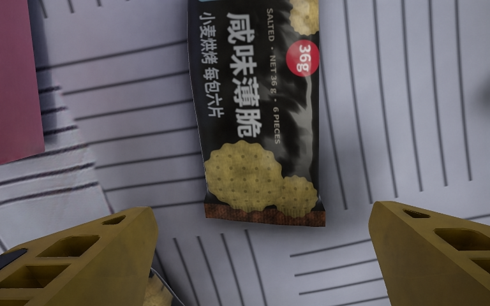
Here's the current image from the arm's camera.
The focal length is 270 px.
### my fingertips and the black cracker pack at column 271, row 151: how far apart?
Approximately 3.2 cm

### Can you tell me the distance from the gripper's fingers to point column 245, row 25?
Approximately 7.2 cm

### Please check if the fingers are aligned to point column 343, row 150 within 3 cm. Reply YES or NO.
NO

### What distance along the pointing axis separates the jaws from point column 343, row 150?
Approximately 4.3 cm

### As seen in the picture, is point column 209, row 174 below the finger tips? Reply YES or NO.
NO

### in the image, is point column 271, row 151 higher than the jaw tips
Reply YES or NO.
YES

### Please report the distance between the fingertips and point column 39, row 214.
Approximately 12.3 cm

